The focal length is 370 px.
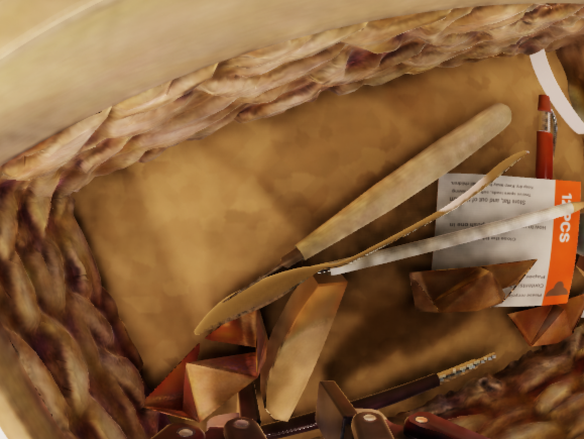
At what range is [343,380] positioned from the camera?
168mm

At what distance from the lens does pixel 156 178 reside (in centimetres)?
14.7

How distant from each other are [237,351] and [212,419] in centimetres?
4.3

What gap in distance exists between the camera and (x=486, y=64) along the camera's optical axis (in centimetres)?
15.8

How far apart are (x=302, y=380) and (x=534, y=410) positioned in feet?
0.400

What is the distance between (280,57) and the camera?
89 millimetres

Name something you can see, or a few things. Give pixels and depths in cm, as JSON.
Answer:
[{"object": "spoon", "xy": [266, 287], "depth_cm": 13.2}, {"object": "elongated orange-tan block", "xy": [308, 309], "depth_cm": 14.0}]

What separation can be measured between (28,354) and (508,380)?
0.730 ft

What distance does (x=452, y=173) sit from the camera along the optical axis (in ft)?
0.530

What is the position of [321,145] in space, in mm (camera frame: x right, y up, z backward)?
(13, 31, -153)

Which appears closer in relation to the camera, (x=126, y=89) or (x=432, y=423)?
(x=126, y=89)

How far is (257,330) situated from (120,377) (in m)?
0.063

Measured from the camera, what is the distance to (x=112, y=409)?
12.3cm

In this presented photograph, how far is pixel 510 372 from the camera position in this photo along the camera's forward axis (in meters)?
0.173

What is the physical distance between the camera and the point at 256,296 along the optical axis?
0.424 feet

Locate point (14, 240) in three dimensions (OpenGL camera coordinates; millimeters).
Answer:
(-92, -5, -99)

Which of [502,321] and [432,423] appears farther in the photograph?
[502,321]

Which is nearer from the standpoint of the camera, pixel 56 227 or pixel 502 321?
pixel 56 227
